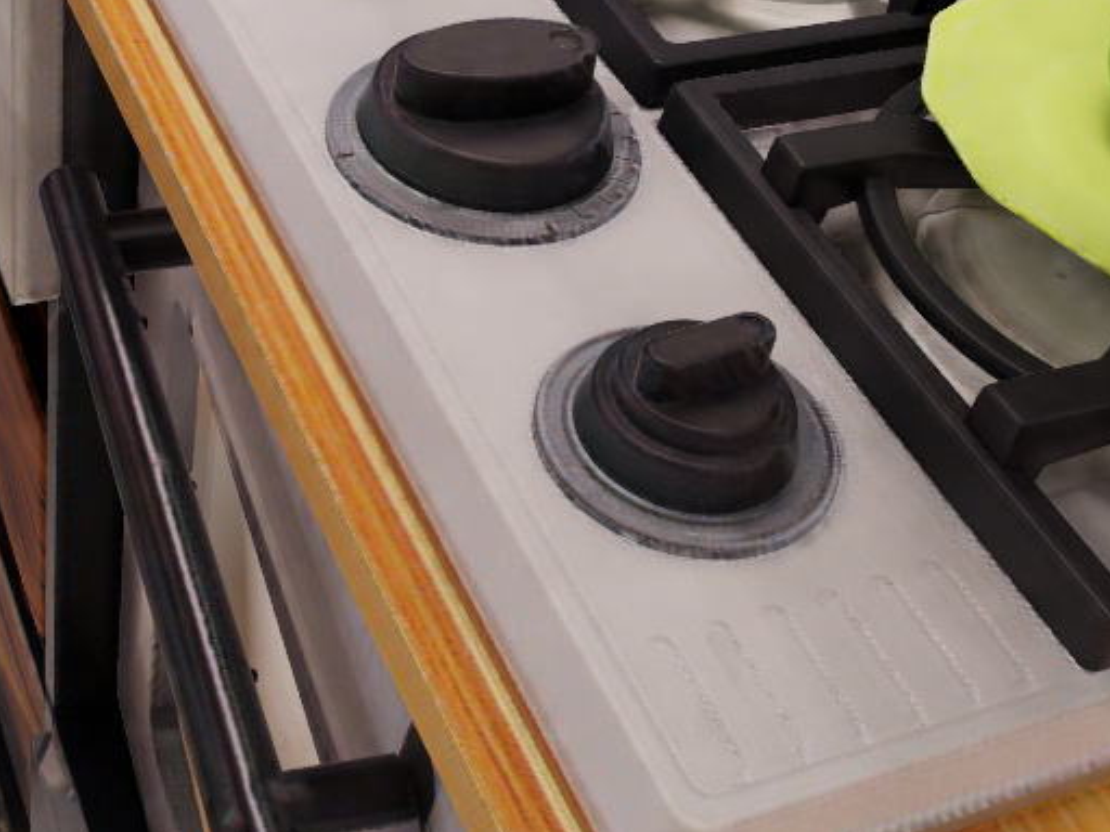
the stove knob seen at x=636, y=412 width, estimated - 0.035 meters.
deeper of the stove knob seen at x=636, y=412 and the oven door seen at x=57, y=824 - The oven door.
